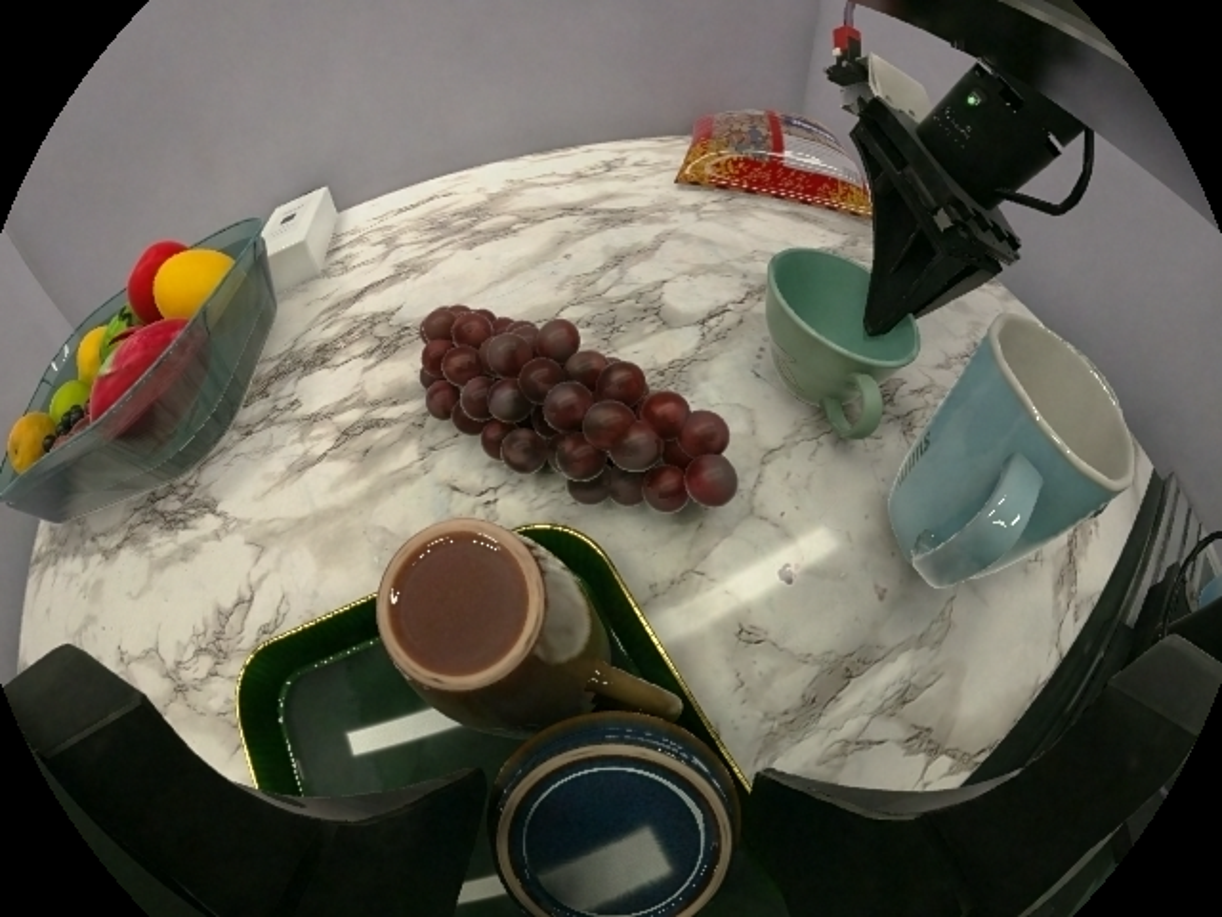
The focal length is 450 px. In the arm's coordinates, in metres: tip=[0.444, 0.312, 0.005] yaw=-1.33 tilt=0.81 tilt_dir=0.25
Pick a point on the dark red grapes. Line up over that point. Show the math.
Dark red grapes: at (650, 425)
Going straight down, the gripper lands at: (620, 758)
Gap right in the picture ≈ 0.013 m
Gap up in the picture ≈ 0.124 m
Picture right, in the arm's axes = (cos(yaw), sin(yaw)) = (cos(-1.33), sin(-1.33)) = (0.238, -0.971)
Picture up, in the arm's axes = (-sin(yaw), cos(yaw)) = (0.971, 0.238)
Move = gap right × picture right + gap up × picture up = 0.013 × (0.238, -0.971) + 0.124 × (0.971, 0.238) = (0.123, 0.017) m
Target = tip + move = (0.444, 0.312) + (0.123, 0.017) = (0.567, 0.329) m
Distance to move = √(0.123² + 0.017²) = 0.124 m
Lined up before the move (within 0.02 m)? 0.124 ≥ 0.02, so no
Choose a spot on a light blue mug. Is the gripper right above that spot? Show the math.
Light blue mug: at (999, 455)
Going straight down, the gripper lands at: (620, 758)
Gap right in the picture ≈ 0.127 m
Gap up in the picture ≈ 0.077 m
Picture right, in the arm's axes = (cos(yaw), sin(yaw)) = (cos(-1.33), sin(-1.33)) = (0.238, -0.971)
Picture up, in the arm's axes = (-sin(yaw), cos(yaw)) = (0.971, 0.238)
Move = gap right × picture right + gap up × picture up = 0.127 × (0.238, -0.971) + 0.077 × (0.971, 0.238) = (0.105, -0.105) m
Target = tip + move = (0.444, 0.312) + (0.105, -0.105) = (0.549, 0.207) m
Distance to move = √(0.105² + (-0.105)²) = 0.148 m
Lined up (within 0.02 m)? 0.148 ≥ 0.02, so no
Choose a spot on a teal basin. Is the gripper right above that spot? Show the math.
Teal basin: at (191, 400)
Going straight down, the gripper lands at: (620, 758)
Gap right in the picture ≈ -0.254 m
Gap up in the picture ≈ 0.146 m
Picture right, in the arm's axes = (cos(yaw), sin(yaw)) = (cos(-1.33), sin(-1.33)) = (0.238, -0.971)
Picture up, in the arm's axes = (-sin(yaw), cos(yaw)) = (0.971, 0.238)
Move = gap right × picture right + gap up × picture up = -0.254 × (0.238, -0.971) + 0.146 × (0.971, 0.238) = (0.081, 0.281) m
Target = tip + move = (0.444, 0.312) + (0.081, 0.281) = (0.525, 0.593) m
Distance to move = √(0.081² + 0.281²) = 0.292 m
Lined up (within 0.02 m)? 0.292 ≥ 0.02, so no
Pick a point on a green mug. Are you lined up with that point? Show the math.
Green mug: at (808, 287)
Going straight down, the gripper lands at: (620, 758)
Gap right in the picture ≈ 0.116 m
Gap up in the picture ≈ 0.232 m
Picture right, in the arm's axes = (cos(yaw), sin(yaw)) = (cos(-1.33), sin(-1.33)) = (0.238, -0.971)
Picture up, in the arm's axes = (-sin(yaw), cos(yaw)) = (0.971, 0.238)
Move = gap right × picture right + gap up × picture up = 0.116 × (0.238, -0.971) + 0.232 × (0.971, 0.238) = (0.253, -0.057) m
Target = tip + move = (0.444, 0.312) + (0.253, -0.057) = (0.697, 0.255) m
Distance to move = √(0.253² + (-0.057)²) = 0.259 m
Lined up (within 0.02 m)? 0.259 ≥ 0.02, so no
